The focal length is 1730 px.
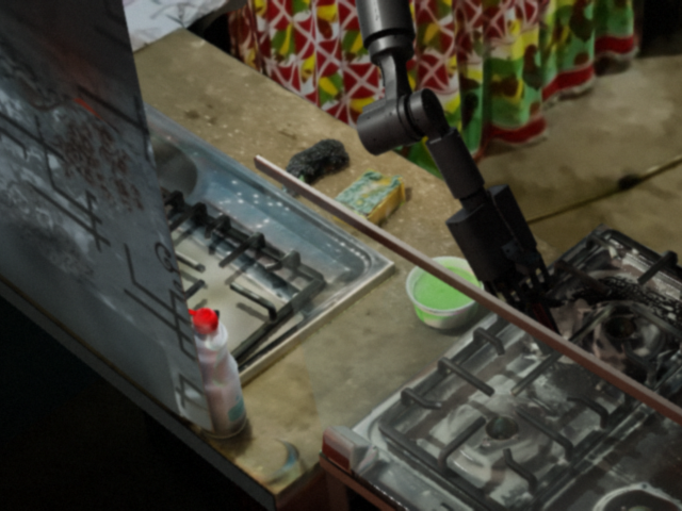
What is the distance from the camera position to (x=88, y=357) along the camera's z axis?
2.611 m

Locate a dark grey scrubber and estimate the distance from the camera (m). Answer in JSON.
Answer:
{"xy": [306, 170], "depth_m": 2.820}

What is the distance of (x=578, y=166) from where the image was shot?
162.13 inches

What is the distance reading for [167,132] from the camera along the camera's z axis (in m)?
2.939

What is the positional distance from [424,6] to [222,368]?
5.297 feet

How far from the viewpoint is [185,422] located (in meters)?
2.473

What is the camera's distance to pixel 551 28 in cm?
414.7

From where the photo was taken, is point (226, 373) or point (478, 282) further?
point (478, 282)

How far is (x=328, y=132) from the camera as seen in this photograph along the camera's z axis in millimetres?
2928

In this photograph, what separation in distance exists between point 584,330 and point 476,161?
1.846m

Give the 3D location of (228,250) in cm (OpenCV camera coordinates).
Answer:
(-17.5, -0.7, 270.9)

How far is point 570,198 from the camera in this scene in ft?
13.245

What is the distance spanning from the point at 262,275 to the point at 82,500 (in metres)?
1.027

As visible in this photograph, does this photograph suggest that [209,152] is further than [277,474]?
Yes

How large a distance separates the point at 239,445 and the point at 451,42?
1.636 metres

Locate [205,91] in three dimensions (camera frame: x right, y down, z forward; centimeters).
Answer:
(-23.8, -28.8, 304.0)

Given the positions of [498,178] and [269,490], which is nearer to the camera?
[269,490]

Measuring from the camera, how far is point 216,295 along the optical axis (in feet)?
8.651
